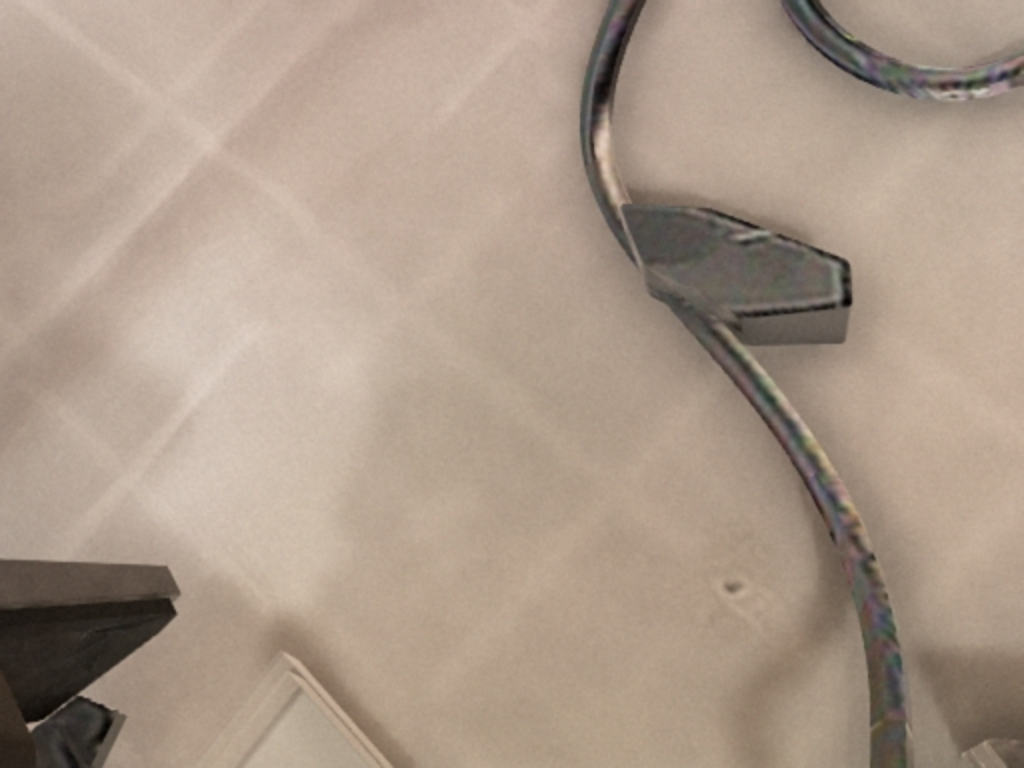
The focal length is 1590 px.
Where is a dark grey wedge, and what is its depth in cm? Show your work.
Position in the image: (769, 271)
Edges: (628, 239), (849, 322)
Apparent span = √((849 - 628)² + (322 - 239)²) = 236 px
Real span ≈ 3.4 cm
Distance from the camera = focal length × real span / apparent span = 1590 × 3.4 / 236 = 22.9 cm
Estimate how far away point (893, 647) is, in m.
0.206
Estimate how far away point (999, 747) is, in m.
0.198
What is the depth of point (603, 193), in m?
0.246
